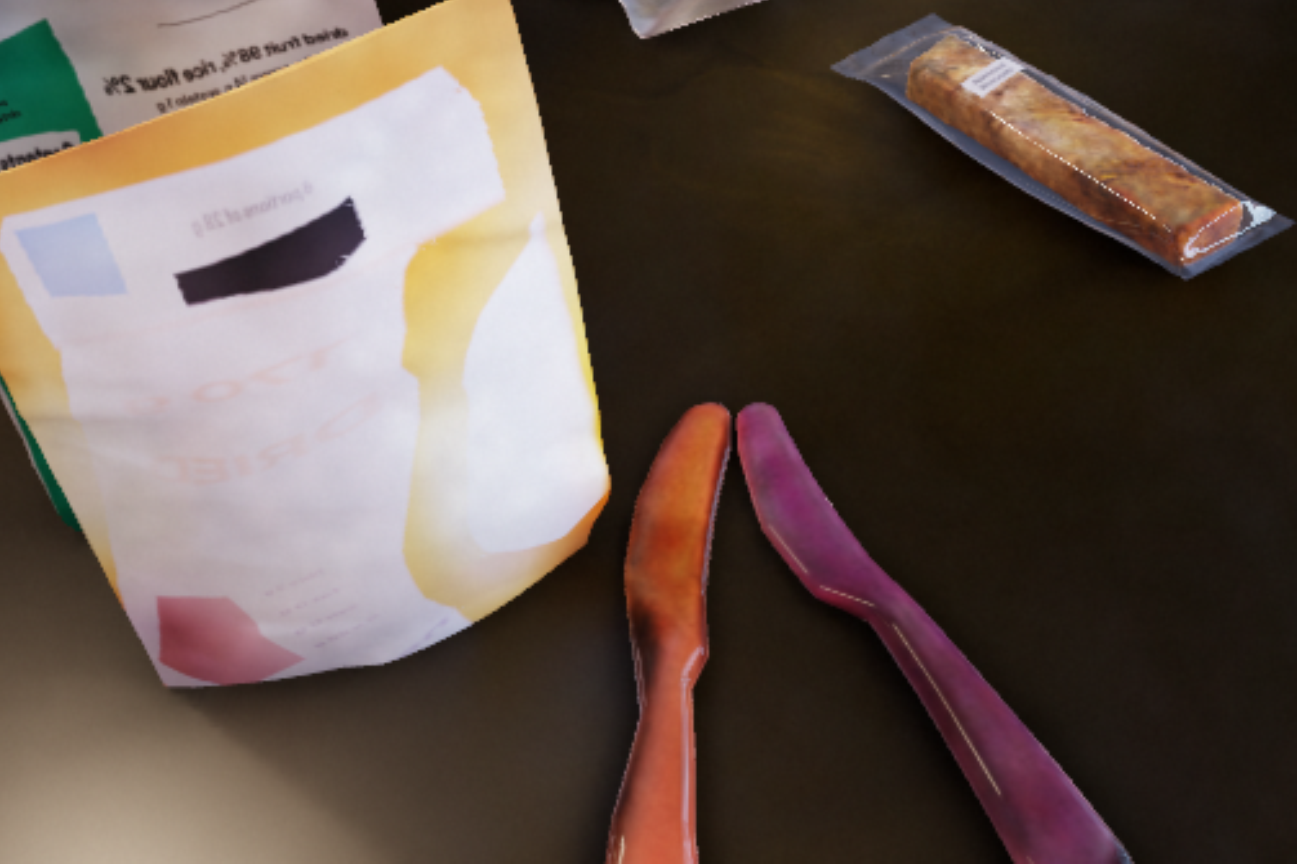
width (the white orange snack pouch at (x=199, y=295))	5.5 inches
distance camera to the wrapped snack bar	20.9 inches
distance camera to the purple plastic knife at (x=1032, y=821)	16.3 inches
